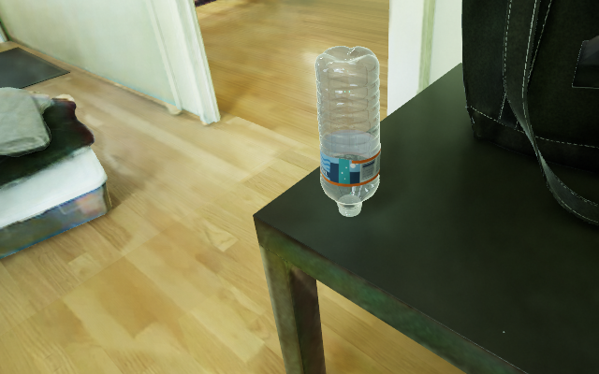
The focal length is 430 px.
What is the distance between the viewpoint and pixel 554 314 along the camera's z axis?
0.383 metres

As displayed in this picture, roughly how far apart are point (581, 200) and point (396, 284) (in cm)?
23.3

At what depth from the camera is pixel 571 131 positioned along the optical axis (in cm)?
51.7

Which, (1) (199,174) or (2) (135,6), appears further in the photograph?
(2) (135,6)

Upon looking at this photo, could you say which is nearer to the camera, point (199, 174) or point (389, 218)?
point (389, 218)

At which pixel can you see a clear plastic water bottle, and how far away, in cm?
(355, 151), 43.4 cm

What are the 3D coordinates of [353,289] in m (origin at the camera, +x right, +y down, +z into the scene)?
(0.057, 0.109, 0.459)

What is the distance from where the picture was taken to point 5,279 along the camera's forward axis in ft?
3.663

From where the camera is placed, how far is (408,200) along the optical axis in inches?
20.65

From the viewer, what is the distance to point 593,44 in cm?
34.8

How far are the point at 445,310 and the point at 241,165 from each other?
109.9cm

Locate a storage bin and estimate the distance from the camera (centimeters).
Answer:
(13, 242), 116.8 centimeters

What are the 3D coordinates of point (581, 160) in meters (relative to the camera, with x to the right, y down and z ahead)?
(0.344, -0.033, 0.528)

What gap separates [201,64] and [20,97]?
0.581 metres

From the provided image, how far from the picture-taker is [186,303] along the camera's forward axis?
99.6 centimetres

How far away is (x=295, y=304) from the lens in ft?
1.937

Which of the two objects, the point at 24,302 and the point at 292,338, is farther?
the point at 24,302

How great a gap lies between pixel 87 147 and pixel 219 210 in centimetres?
47.6

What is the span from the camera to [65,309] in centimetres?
101.7
